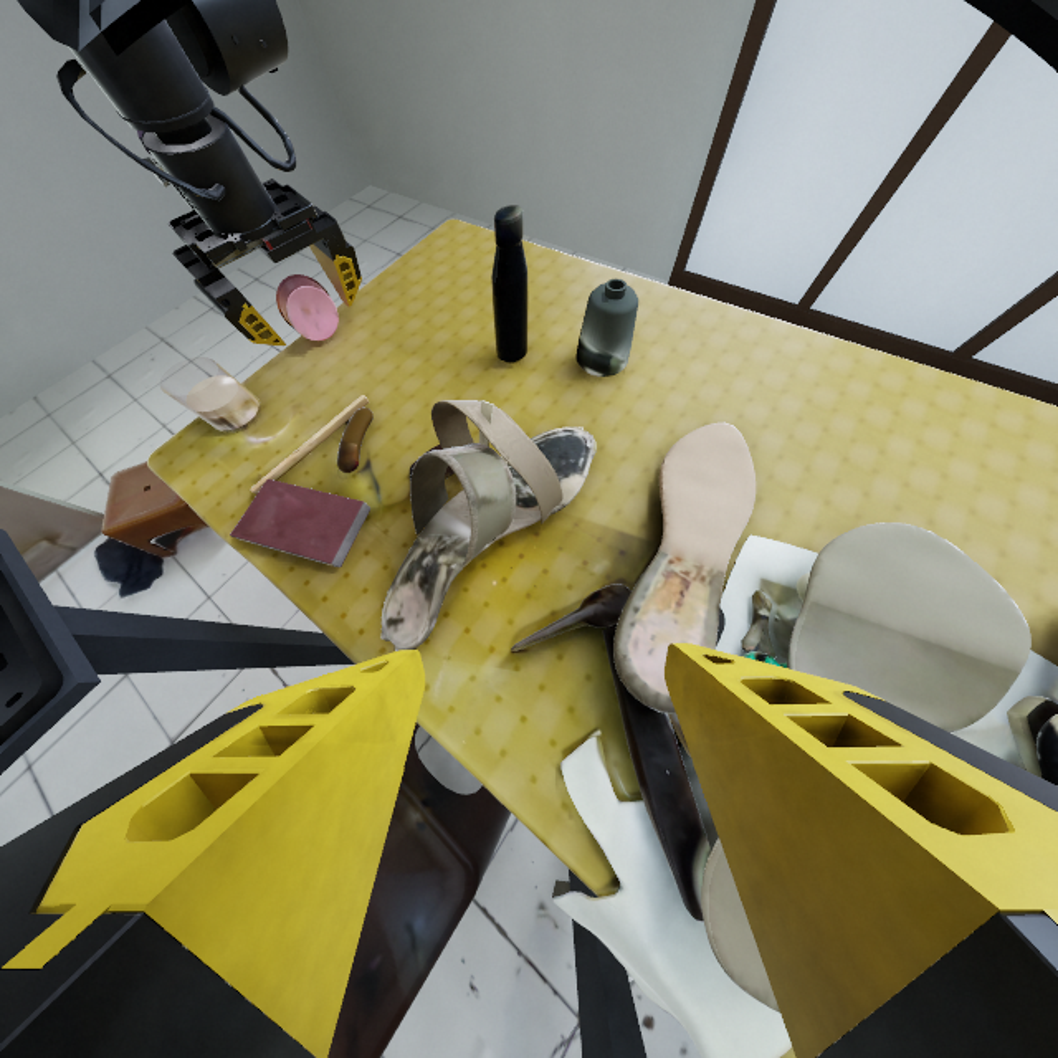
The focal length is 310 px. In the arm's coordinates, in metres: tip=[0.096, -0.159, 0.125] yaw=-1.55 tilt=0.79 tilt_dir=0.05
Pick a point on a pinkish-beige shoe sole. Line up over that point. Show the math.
Pinkish-beige shoe sole: pixel (663, 602)
Spot straight below the gripper: (548, 659)
Gap right in the image ~ 0.072 m
Gap up in the image ~ 0.030 m
Image right, in the arm's axes = (cos(yaw), sin(yaw)) = (cos(-1.55), sin(-1.55)) = (0.021, -1.000)
Image up, in the arm's axes = (-sin(yaw), cos(yaw)) = (1.000, 0.021)
Move = gap right * image right + gap up * image up = 0.072 * (0.021, -1.000) + 0.030 * (1.000, 0.021) = (0.032, -0.071) m
New position = tip + move = (0.096, -0.159) + (0.032, -0.071) = (0.128, -0.230) m
Length of the move = sqrt(0.032**2 + (-0.071)**2) = 0.078 m
Lined up before the move (within 0.02 m)? 0.078 >= 0.02, so no
